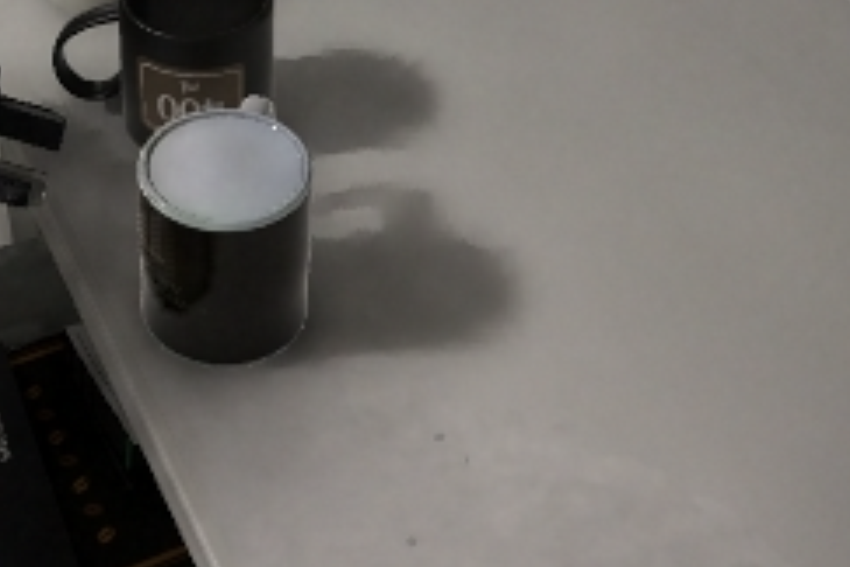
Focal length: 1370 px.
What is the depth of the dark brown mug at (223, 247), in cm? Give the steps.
True span ≈ 13.0 cm
Endpoints: (223, 109), (223, 367)
Span in pixels = 367 - 109 = 258 px
Depth = focal length × true span / span in pixels = 1370 × 13.0 / 258 = 69.0 cm
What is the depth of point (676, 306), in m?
0.755
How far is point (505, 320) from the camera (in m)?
0.741
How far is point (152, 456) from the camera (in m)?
0.691
